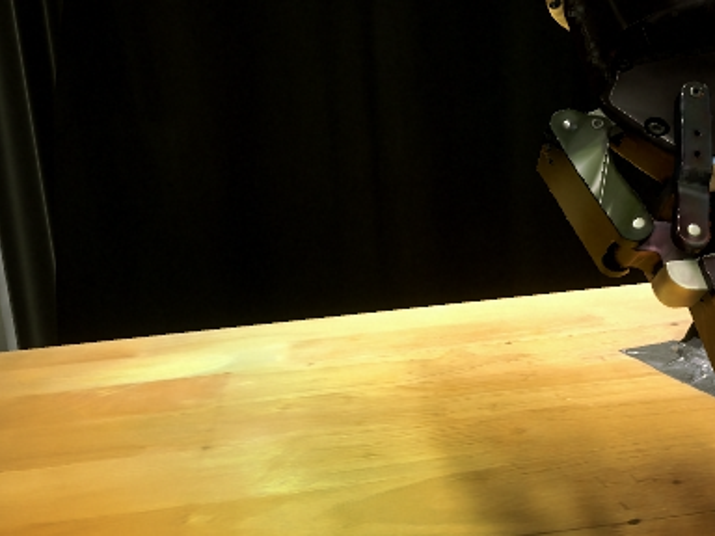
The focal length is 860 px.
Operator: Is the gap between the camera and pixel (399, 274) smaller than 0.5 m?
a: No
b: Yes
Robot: a
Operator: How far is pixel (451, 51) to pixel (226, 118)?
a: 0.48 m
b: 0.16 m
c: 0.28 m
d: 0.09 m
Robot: c
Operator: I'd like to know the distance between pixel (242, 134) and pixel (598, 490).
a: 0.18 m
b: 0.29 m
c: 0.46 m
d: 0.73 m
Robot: d
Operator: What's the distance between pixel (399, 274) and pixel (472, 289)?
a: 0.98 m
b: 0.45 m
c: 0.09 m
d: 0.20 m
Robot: c
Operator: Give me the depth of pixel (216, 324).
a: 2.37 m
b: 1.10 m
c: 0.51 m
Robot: b
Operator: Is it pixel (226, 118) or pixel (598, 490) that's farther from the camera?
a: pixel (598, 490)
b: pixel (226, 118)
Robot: b
